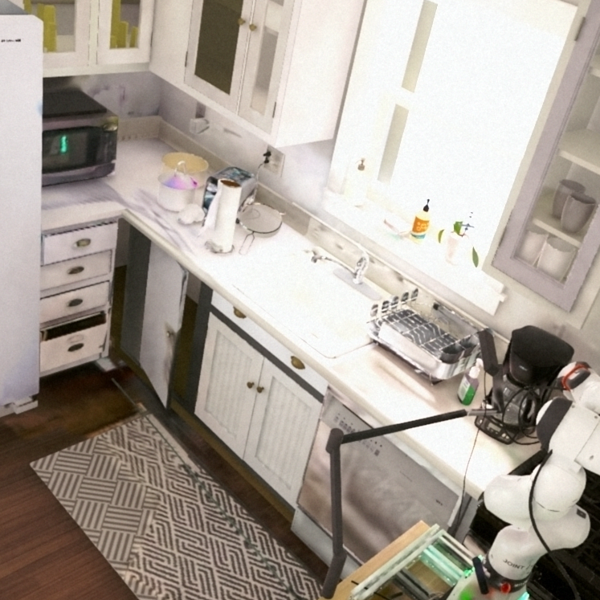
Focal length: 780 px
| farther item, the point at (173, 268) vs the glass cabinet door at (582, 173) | point at (173, 268) |
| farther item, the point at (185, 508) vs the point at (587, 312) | point at (185, 508) |
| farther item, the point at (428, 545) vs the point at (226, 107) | point at (226, 107) |
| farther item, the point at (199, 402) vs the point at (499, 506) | point at (199, 402) |
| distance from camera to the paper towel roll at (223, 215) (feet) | 10 |
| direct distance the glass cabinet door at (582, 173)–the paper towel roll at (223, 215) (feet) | 5 |
